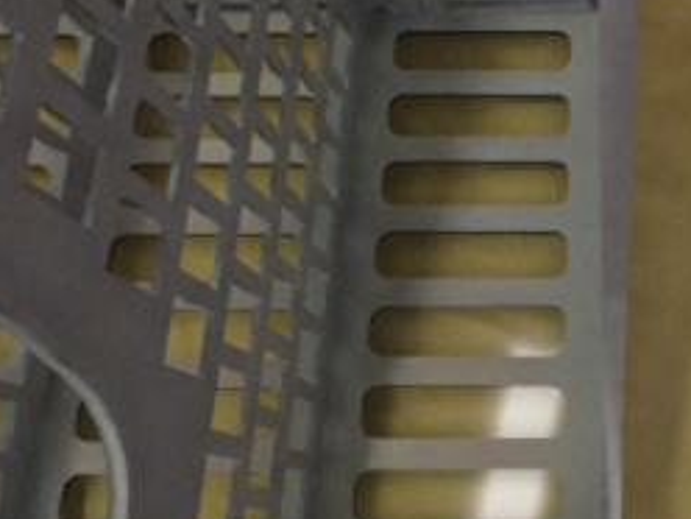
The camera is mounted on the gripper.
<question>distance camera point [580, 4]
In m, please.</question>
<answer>0.23 meters</answer>
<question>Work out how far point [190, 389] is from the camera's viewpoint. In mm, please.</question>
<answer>156 millimeters</answer>
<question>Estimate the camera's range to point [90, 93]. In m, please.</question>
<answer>0.27 meters</answer>
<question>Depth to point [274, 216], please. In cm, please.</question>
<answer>19 centimeters</answer>
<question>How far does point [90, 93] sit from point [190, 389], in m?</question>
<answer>0.14 meters</answer>
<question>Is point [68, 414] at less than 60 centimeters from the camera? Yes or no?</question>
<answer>yes</answer>
